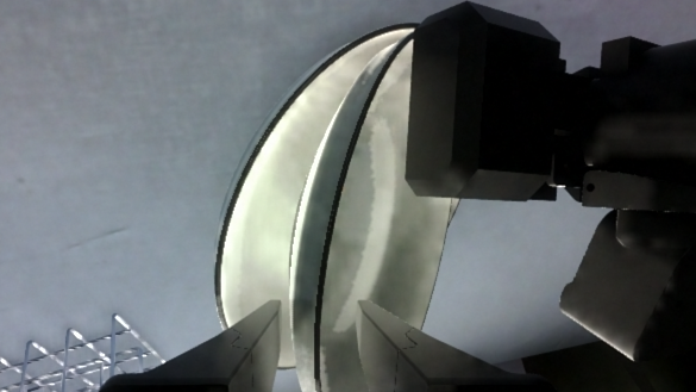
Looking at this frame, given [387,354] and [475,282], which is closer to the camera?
[387,354]

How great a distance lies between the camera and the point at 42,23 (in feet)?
0.63

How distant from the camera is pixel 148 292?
32.8 cm

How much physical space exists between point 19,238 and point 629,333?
0.29m

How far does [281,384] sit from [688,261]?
39.5cm

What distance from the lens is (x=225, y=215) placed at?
0.18m

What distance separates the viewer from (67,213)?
0.26 m

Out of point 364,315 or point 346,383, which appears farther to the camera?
point 346,383

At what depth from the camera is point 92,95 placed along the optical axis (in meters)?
0.22

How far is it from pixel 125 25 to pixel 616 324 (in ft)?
0.72

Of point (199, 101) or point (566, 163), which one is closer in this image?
point (566, 163)

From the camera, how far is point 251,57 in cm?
23.0

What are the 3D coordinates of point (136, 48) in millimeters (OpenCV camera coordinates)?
(-90, -63, 210)

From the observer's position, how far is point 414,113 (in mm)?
173

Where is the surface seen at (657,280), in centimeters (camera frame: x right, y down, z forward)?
(10.1, 2.8, 17.4)

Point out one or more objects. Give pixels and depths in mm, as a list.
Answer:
- silver wire rack (101, 358): 307 mm

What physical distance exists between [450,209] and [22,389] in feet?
0.95

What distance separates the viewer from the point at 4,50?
0.636 feet
